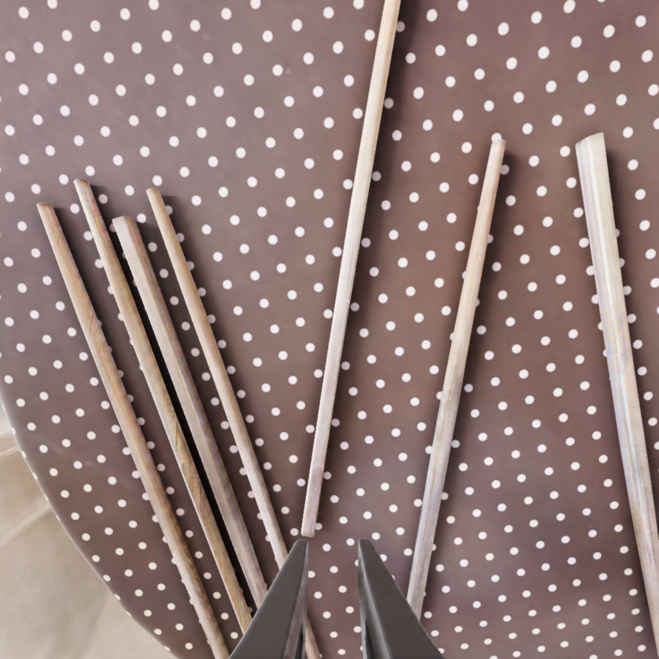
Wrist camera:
Input: Quick sanity check: the wooden chopstick at pixel <443, 422> more than 47 millimeters out from the camera? Format: JSON
Output: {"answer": true}
Input: Tell me the distance from the viewpoint to point <647, 283>. [millimetres] Format: JSON
Output: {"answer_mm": 112}
Input: How far does the camera sit from point <286, 86> in millimetres? Format: JSON
Output: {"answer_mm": 105}
Input: Find the distance between point <437, 180> and the camera. [millimetres] Format: JSON
Output: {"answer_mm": 109}
